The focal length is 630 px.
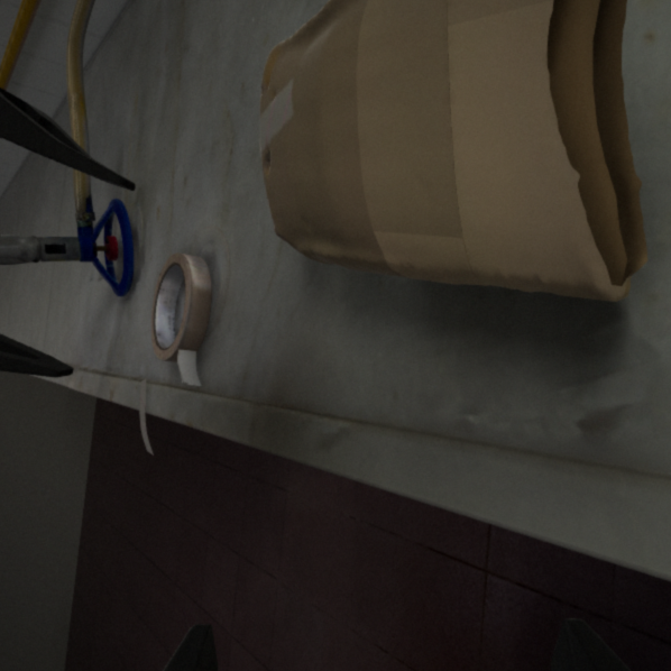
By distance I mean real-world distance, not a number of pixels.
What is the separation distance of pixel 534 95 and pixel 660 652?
1190 mm

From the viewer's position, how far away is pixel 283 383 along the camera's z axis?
16.46 inches

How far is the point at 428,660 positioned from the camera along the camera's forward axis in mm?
1510

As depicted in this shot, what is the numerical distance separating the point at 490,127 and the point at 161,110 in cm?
61.5

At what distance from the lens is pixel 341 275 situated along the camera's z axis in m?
0.38

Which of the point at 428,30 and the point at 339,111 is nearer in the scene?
the point at 428,30

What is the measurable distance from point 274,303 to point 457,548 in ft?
3.96

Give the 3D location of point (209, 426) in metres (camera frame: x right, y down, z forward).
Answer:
(-0.100, 0.072, 0.497)

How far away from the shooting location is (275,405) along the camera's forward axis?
0.42m

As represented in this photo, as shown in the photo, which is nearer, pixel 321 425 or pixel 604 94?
pixel 604 94

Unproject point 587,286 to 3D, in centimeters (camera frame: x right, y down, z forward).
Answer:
(7.5, -1.5, 18.8)

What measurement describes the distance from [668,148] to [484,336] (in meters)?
0.10

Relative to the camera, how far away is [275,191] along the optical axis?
321 mm

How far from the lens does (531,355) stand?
0.26 m

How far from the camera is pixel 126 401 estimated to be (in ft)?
2.25

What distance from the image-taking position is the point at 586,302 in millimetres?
237

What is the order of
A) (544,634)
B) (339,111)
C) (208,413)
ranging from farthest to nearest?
(544,634) → (208,413) → (339,111)
